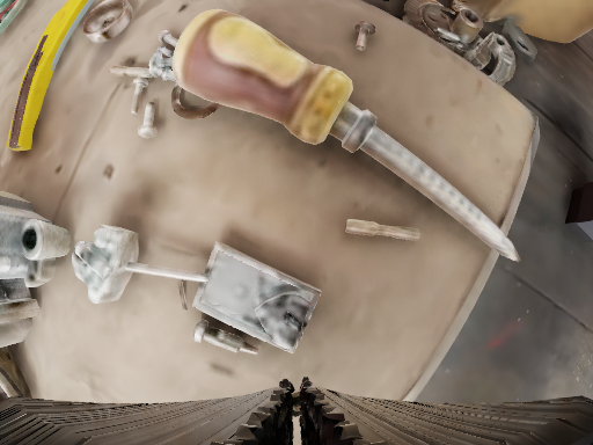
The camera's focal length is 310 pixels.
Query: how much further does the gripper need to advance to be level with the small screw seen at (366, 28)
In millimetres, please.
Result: approximately 16mm
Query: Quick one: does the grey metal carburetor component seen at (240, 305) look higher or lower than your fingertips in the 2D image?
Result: higher
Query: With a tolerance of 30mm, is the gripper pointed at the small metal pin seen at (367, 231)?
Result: no
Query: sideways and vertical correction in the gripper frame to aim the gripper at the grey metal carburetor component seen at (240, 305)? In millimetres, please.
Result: 19mm left, 28mm up
